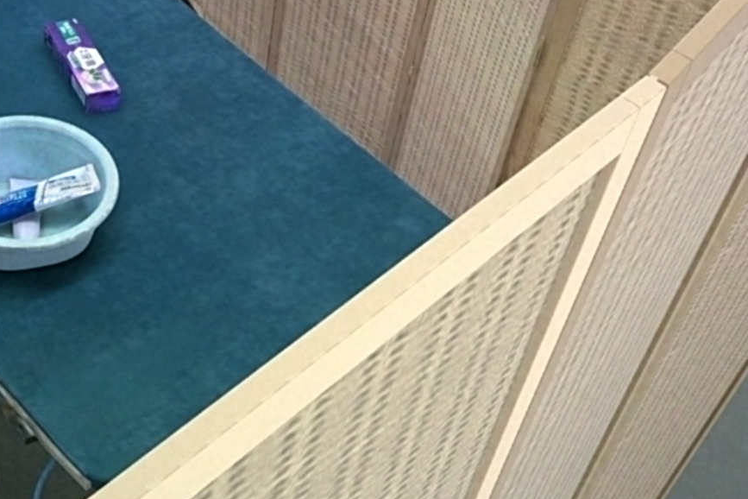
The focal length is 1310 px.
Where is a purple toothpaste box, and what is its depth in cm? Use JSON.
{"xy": [67, 57], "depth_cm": 207.1}
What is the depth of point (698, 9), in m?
1.856
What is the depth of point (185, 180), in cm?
198.0
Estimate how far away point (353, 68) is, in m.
2.923
